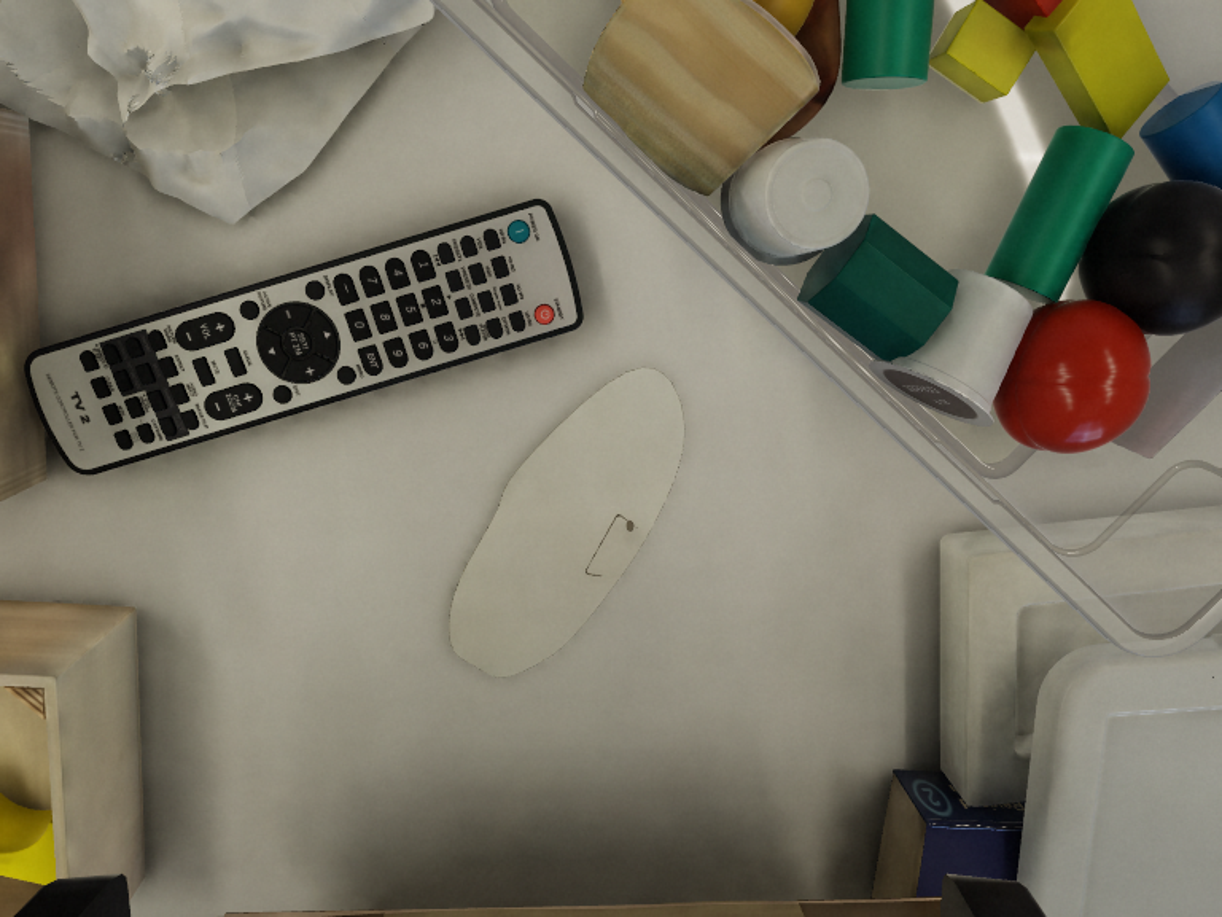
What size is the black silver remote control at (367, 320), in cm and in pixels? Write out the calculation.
Actual size ≈ 20.6 cm
Opposite edges: (39, 419), (570, 259)
Size in pixels = √((570 − 39)² + (419 − 259)²) = 555 px
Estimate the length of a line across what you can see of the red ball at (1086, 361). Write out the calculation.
Actual size ≈ 5.7 cm
Opposite edges: (1048, 450), (1112, 305)
Size in pixels = √((1112 − 1048)² + (450 − 305)²) = 158 px
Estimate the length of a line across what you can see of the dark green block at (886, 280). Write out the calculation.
Actual size ≈ 4.0 cm
Opposite edges: (844, 335), (914, 245)
Size in pixels = √((914 − 844)² + (335 − 245)²) = 114 px
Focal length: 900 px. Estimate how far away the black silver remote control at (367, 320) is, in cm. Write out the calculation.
Distance from the camera = focal length × actual size / size in pixels = 900 × 20.6 / 555 = 33.4 cm
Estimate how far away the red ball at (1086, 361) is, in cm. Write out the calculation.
Distance from the camera = focal length × actual size / size in pixels = 900 × 5.7 / 158 = 32.5 cm
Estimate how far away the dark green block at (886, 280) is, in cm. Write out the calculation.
Distance from the camera = focal length × actual size / size in pixels = 900 × 4.0 / 114 = 31.6 cm
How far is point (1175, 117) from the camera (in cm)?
33.4
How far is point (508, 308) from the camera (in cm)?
33.7
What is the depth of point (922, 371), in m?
0.329
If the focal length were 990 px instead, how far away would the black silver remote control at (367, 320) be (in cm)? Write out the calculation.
Distance from the camera = focal length × actual size / size in pixels = 990 × 20.6 / 555 = 36.7 cm
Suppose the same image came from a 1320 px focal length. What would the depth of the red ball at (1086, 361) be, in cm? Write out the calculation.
Distance from the camera = focal length × actual size / size in pixels = 1320 × 5.7 / 158 = 47.6 cm
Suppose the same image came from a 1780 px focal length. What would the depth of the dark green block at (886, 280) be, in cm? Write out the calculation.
Distance from the camera = focal length × actual size / size in pixels = 1780 × 4.0 / 114 = 62.5 cm
